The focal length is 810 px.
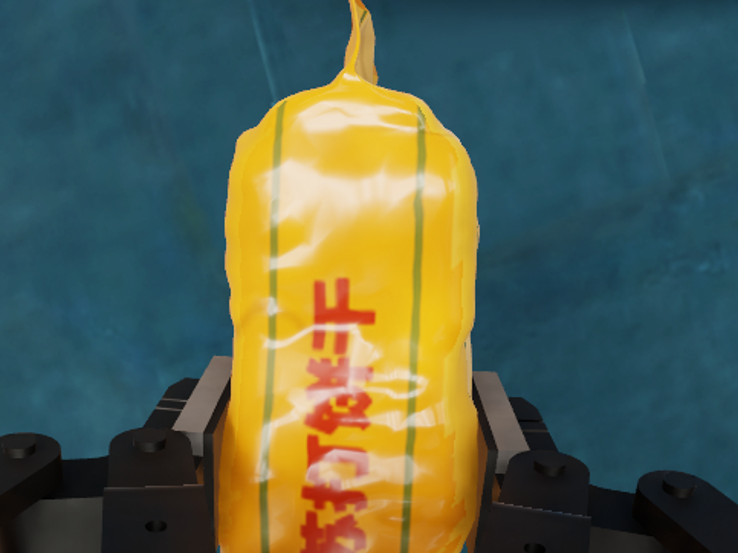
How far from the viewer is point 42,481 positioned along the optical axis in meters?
0.10

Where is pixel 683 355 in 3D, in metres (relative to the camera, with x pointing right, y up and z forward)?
(0.130, -0.032, 0.319)

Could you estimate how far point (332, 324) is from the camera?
12.6cm

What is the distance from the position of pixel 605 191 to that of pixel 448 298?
21.2 centimetres

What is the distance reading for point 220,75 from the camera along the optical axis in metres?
0.31

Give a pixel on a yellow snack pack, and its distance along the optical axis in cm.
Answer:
(321, 414), 12.3 cm

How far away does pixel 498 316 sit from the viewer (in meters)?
0.32

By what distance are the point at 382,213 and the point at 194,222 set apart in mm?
204

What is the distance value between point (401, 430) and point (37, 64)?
0.26 metres

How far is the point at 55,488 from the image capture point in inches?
4.18

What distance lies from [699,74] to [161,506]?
29.7 cm

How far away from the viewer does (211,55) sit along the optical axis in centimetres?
30.9

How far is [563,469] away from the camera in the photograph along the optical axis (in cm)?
11.1

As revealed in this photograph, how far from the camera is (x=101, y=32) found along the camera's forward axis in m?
0.31

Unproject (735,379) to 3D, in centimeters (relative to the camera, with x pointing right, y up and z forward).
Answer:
(15.5, -4.4, 32.0)
